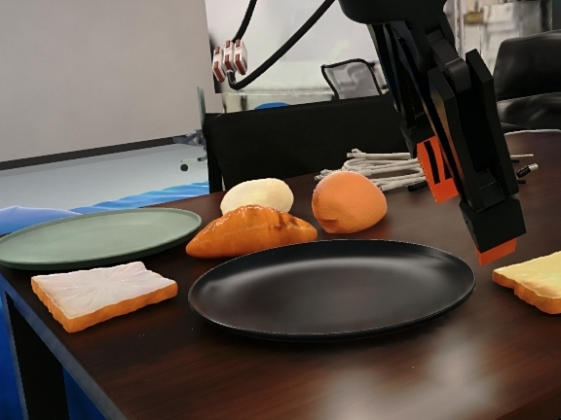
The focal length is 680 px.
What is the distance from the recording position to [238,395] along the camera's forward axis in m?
0.450

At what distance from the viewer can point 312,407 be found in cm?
42.5

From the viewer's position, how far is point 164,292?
63.6cm

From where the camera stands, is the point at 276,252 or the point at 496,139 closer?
the point at 496,139

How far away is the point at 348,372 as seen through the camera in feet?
1.531

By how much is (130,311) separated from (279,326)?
15.5cm

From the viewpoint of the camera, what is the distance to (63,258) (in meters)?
0.815

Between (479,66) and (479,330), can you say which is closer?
(479,66)

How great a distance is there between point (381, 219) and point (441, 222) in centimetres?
8.1

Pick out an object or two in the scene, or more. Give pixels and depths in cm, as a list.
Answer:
- orange bread roll [339, 200]: 81.4 cm
- yellow bread slice [537, 285]: 55.8 cm
- dark plate [318, 284]: 63.9 cm

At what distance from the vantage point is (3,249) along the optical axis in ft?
2.794

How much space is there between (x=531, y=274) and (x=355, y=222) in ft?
0.892

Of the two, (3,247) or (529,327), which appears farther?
(3,247)

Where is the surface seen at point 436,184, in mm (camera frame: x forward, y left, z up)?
(537, -124, 21)

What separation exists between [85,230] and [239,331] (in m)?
0.499

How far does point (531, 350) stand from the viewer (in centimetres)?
47.4

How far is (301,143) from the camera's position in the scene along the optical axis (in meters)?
1.360

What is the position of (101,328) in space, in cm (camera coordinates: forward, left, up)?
(59.2, 15.5, -10.3)
